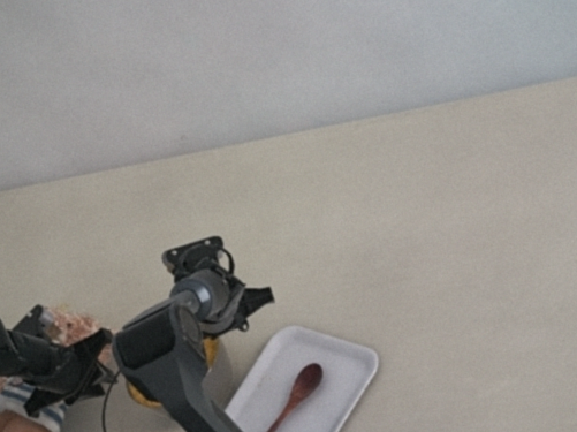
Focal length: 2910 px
The range from the camera to point (379, 364) is 3.88m.
Measured from the camera, the brown wooden spoon @ (313, 370) is 3.92m away.
The z-distance from the camera to point (528, 15) is 3.92m.
The distance from the camera to point (431, 76) comes out to 4.08m.
Point (465, 184) has a depth from the camera of 3.99m.
Judging by eye, point (134, 61) is 4.19m from the camera.
